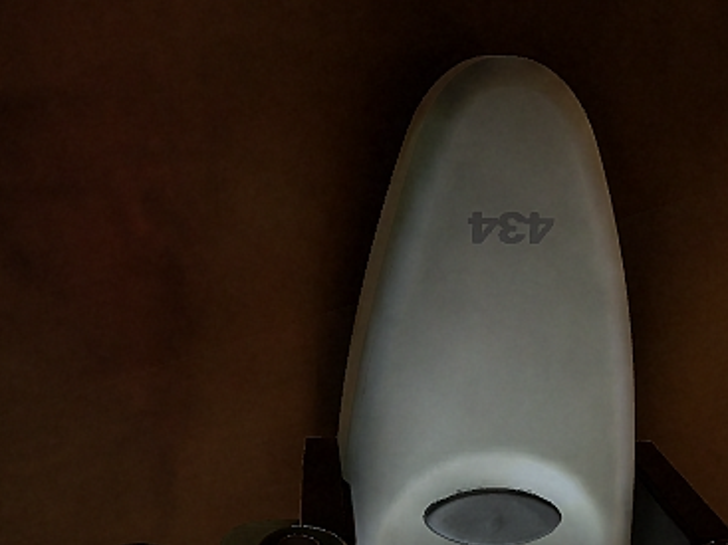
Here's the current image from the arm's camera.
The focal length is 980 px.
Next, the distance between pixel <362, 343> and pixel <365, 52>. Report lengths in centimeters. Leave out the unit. 4.8
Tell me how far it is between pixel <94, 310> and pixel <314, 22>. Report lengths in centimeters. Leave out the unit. 6.0
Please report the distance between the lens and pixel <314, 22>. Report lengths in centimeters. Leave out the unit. 15.6
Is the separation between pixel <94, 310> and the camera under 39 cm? Yes.
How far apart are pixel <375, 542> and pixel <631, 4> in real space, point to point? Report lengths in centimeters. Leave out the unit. 9.3
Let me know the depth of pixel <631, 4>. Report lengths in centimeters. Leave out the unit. 16.0
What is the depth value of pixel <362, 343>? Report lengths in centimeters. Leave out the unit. 14.4
